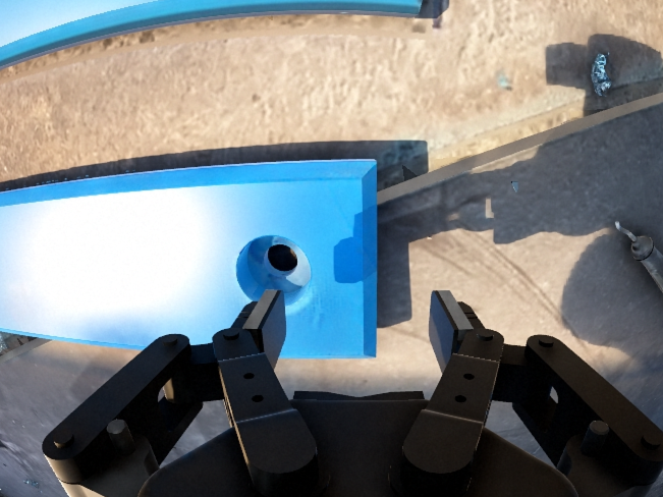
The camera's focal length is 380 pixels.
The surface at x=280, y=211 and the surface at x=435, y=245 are 0.094m apart.
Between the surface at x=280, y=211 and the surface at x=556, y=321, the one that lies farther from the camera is the surface at x=556, y=321.
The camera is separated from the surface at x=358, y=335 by 0.198m.
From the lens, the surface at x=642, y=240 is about 0.203m away.
